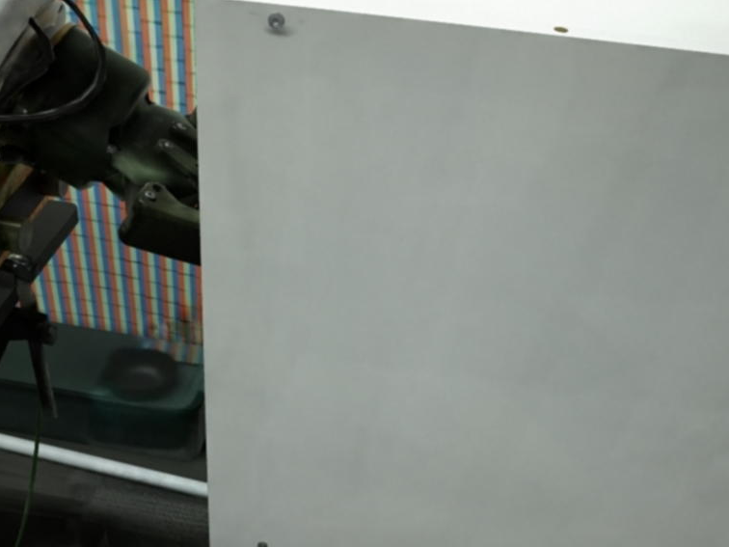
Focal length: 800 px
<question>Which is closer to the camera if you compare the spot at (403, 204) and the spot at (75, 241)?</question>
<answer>The spot at (403, 204).</answer>
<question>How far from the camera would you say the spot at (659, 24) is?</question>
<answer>~30.1 centimetres.</answer>
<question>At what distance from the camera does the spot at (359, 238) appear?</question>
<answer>~33.2 centimetres.</answer>
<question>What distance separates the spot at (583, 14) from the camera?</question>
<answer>~30.3 centimetres.</answer>
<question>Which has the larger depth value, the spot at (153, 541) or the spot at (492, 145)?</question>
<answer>The spot at (153, 541).</answer>
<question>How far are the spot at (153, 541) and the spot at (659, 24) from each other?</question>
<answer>~165.8 centimetres.</answer>
